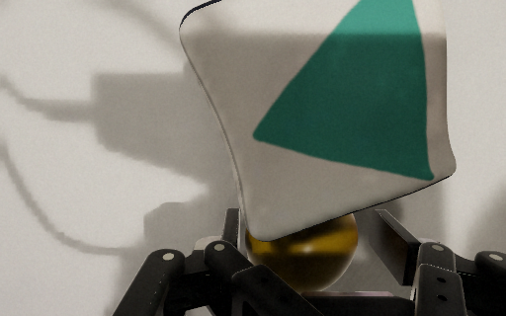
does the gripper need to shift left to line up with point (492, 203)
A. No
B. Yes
A
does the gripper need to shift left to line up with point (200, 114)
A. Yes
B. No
A
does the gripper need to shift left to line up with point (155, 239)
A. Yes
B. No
A
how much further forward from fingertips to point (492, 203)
17 millimeters
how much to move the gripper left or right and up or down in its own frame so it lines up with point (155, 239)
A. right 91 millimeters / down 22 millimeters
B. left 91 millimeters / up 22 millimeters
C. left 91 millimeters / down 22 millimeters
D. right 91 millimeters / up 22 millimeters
C
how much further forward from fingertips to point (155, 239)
15 millimeters
